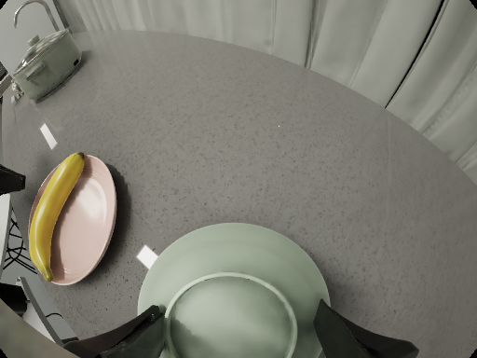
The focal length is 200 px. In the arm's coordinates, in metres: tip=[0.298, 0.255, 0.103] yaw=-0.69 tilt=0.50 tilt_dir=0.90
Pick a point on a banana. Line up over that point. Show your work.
Banana: at (63, 180)
Spot straight below the gripper: (239, 301)
Error right in the image ≈ -0.242 m
Error up in the image ≈ 0.124 m
Image right, in the arm's axes = (cos(yaw), sin(yaw)) = (cos(-0.69), sin(-0.69)) = (0.771, -0.637)
Image up, in the arm's axes = (-sin(yaw), cos(yaw)) = (0.637, 0.771)
Move = error right × image right + error up × image up = -0.242 × (0.771, -0.637) + 0.124 × (0.637, 0.771) = (-0.108, 0.250) m
Goal = tip + move = (0.298, 0.255) + (-0.108, 0.250) = (0.190, 0.505) m
Length of the move = √((-0.108)² + 0.250²) = 0.272 m
Lined up before the move (within 0.02 m)? 0.272 ≥ 0.02, so no
